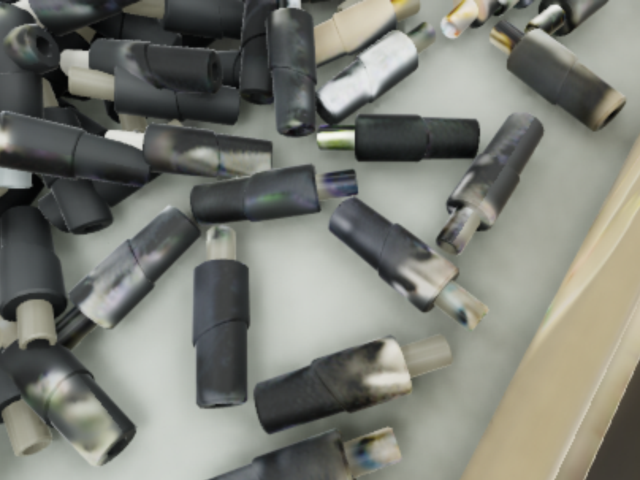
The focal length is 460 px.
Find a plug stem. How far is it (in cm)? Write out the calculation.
Pixel: (125, 160)
Edges: (40, 173), (49, 121)
Apparent span = √((49 - 40)² + (173 - 121)²) = 53 px
Real span ≈ 1.7 cm
Depth = focal length × real span / apparent span = 460 × 1.7 / 53 = 14.8 cm
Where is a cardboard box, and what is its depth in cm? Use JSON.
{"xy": [609, 346], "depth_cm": 6.1}
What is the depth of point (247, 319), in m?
0.144
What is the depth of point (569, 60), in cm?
16.7
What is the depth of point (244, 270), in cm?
14.9
